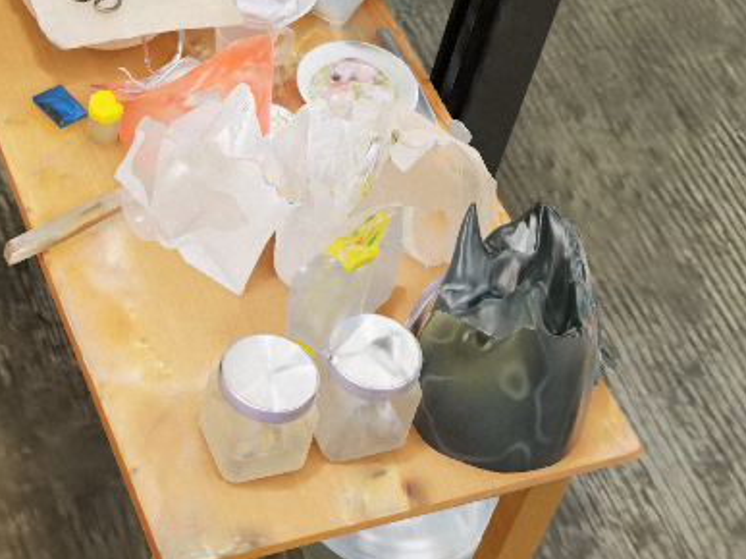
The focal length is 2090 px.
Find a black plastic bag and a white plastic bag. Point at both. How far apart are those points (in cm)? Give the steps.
Black plastic bag: pixel (479, 338), depth: about 235.4 cm
White plastic bag: pixel (189, 180), depth: about 255.1 cm
Difference across the image: about 35.8 cm
Depth difference = 255.1 - 235.4 = 19.7 cm
Straight-line distance = sqrt(difference across the image^2 + depth difference^2) = sqrt(35.8^2 + 19.7^2) = 40.9 cm
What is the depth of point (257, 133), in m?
2.556
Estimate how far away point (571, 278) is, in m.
2.369
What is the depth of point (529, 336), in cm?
233.5
